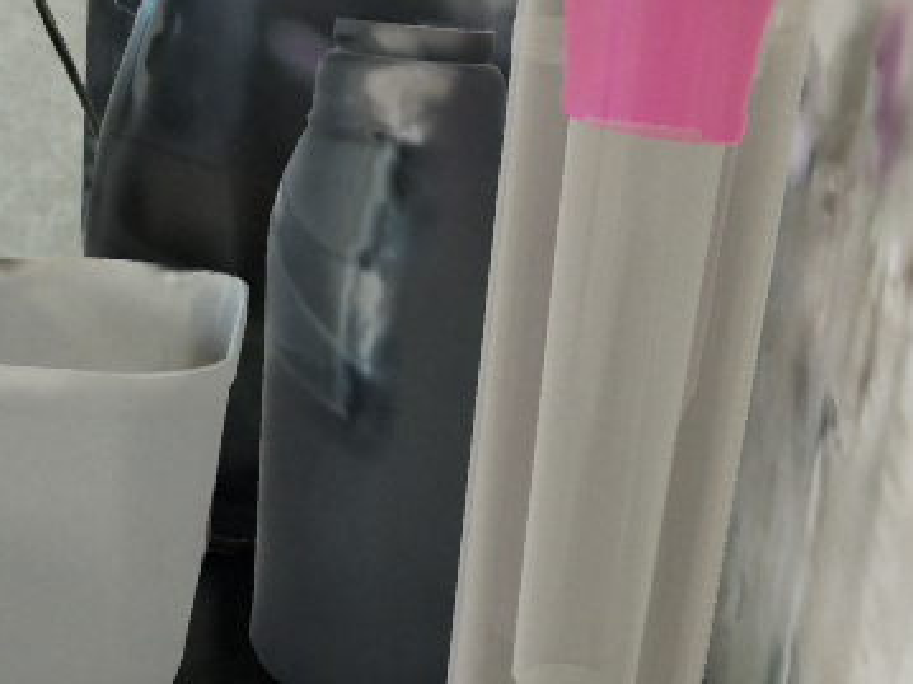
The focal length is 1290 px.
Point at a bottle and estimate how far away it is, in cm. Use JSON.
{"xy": [631, 97], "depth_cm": 32.3}
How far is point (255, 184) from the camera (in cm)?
56.4
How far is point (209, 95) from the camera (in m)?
0.563
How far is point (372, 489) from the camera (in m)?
0.441
